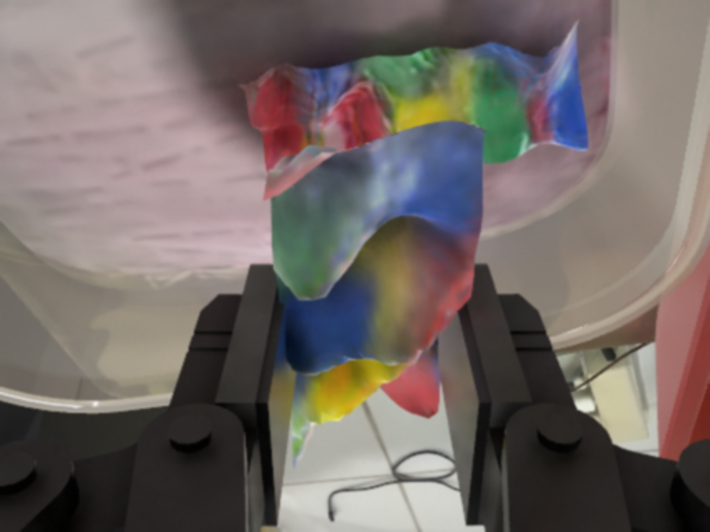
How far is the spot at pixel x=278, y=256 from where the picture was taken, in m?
0.100 metres from the camera.
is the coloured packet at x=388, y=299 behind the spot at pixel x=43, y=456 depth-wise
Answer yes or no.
Yes.
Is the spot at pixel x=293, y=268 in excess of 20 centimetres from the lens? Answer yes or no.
No.
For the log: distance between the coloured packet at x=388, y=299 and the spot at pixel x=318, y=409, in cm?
Roughly 3.7 centimetres in a straight line.
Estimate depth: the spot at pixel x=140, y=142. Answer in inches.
The spot at pixel x=140, y=142 sits about 7.3 inches away.
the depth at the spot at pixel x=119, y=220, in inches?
I'd estimate 8.3 inches.
